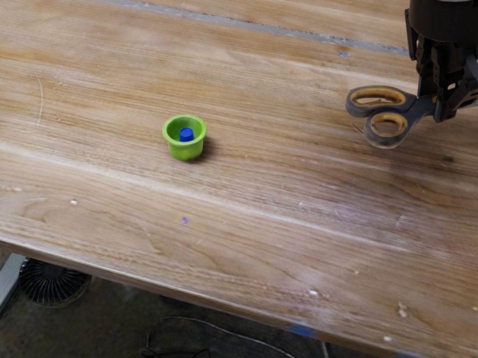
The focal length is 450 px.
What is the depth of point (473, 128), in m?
0.597
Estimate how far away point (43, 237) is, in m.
0.465
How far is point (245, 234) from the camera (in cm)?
47.8
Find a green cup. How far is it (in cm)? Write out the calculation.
Pixel: (171, 131)
Endpoints: (184, 114), (184, 161)
Size in the image = 161 - 114 = 47 px
True size ≈ 5.7 cm
Distance = focal length · true size / size in the image = 450 · 5.7 / 47 = 54.6 cm
